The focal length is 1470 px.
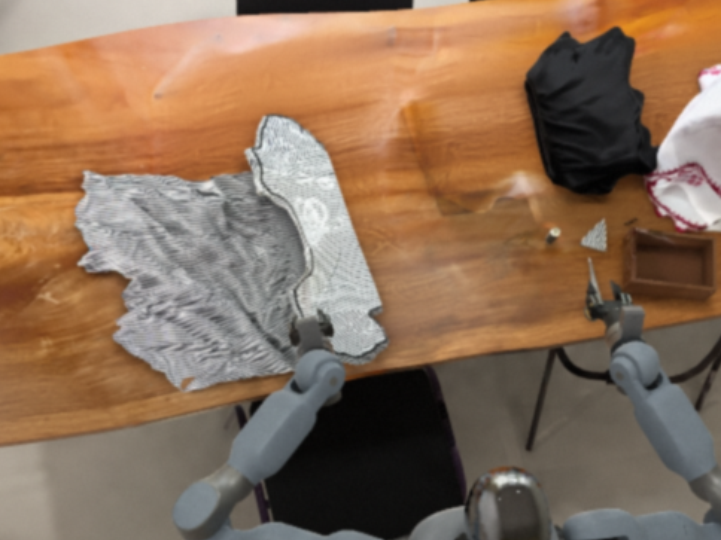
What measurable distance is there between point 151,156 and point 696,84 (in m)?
1.349

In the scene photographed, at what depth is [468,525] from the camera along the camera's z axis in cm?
242.7

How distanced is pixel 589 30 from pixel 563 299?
2.379ft

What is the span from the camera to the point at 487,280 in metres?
3.363

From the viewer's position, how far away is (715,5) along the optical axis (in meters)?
3.711

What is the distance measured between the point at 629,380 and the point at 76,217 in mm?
1283

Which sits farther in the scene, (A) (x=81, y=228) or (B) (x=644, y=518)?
(A) (x=81, y=228)

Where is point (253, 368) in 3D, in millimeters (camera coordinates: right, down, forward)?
(-232, 214, 3208)

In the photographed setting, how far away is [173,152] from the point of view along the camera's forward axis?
3.388 m

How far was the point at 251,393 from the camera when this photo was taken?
3.200 meters

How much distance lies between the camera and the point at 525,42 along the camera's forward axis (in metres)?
3.604

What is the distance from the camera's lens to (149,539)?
381.4 cm

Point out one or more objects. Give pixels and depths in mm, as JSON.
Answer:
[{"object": "wooden box", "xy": [665, 253], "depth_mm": 3431}, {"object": "black garment", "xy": [607, 142], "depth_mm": 3402}]

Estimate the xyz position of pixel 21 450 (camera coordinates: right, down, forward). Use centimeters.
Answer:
(-88.5, 47.1, 386.3)

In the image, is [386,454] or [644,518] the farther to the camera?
[386,454]

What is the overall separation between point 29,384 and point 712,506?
143.8 centimetres

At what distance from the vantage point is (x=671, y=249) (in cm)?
343.7

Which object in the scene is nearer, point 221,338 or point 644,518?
point 644,518
